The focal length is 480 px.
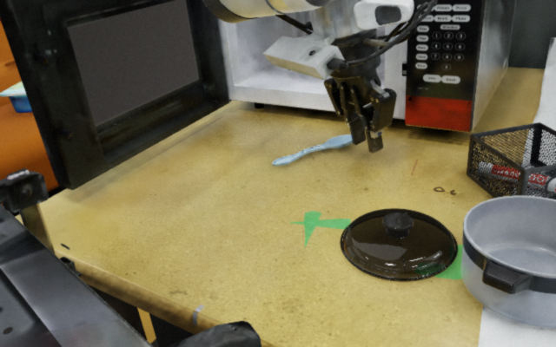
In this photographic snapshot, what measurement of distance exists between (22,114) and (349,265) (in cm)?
202.7

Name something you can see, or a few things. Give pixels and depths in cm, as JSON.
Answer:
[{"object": "dark pot lid", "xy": [423, 238], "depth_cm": 49.8}, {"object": "black mesh basket", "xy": [538, 130], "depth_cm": 63.2}]

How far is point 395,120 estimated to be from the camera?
841mm

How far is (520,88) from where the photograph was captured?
0.92 metres

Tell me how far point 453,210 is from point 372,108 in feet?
0.60

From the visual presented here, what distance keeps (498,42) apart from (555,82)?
22.1cm

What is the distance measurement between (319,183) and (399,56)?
250 mm

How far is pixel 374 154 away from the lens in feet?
2.38

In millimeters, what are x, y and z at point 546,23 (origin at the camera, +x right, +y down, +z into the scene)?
(566, -317, 1006)

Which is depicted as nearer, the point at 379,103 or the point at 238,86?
the point at 379,103

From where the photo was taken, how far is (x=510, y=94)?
899 millimetres

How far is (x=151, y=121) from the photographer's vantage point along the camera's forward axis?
79.7 centimetres

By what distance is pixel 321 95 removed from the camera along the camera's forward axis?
84.7 cm

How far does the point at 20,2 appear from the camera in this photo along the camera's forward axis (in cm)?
55.9

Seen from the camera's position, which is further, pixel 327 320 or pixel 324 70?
pixel 324 70

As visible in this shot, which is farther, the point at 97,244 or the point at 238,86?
the point at 238,86

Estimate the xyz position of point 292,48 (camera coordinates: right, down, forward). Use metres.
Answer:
(0.018, -0.161, 0.610)

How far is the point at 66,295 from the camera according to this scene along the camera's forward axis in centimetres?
32.1
